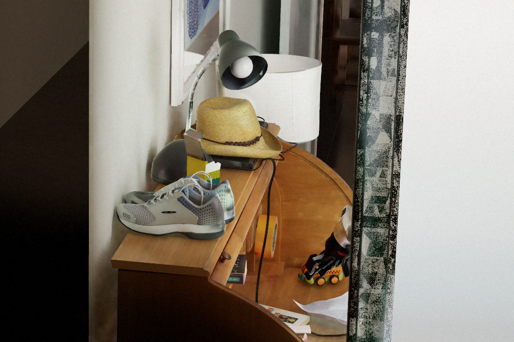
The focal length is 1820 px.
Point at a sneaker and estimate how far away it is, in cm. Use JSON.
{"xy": [187, 220], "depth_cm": 425.9}
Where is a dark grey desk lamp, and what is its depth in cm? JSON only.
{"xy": [239, 61], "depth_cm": 449.4}
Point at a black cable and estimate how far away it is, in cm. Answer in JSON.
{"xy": [258, 281], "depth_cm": 497.1}
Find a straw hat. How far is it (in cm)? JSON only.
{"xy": [220, 131], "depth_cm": 487.0}
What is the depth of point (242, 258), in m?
4.828
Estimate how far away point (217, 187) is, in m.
4.348
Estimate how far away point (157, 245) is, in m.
4.220
